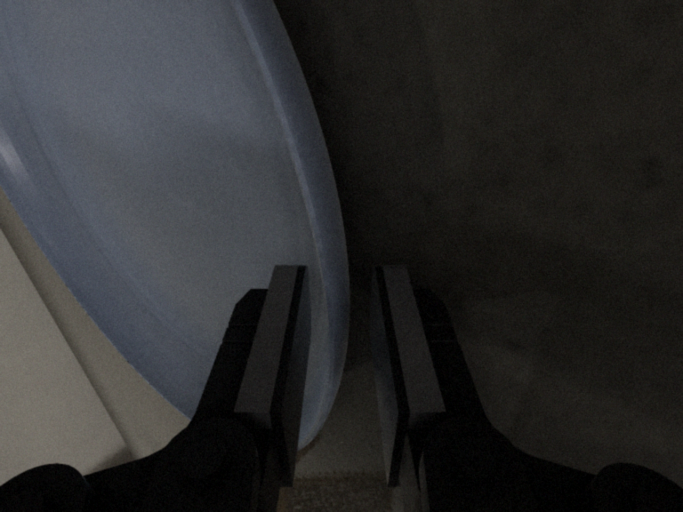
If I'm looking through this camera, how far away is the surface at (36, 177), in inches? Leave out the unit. 8.3
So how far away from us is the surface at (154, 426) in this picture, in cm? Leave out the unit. 42.1
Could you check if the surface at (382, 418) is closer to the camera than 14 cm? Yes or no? yes
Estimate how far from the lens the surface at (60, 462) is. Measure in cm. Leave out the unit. 61.2
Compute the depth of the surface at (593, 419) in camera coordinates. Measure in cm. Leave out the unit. 8.0
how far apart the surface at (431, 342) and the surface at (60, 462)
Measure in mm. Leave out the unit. 785
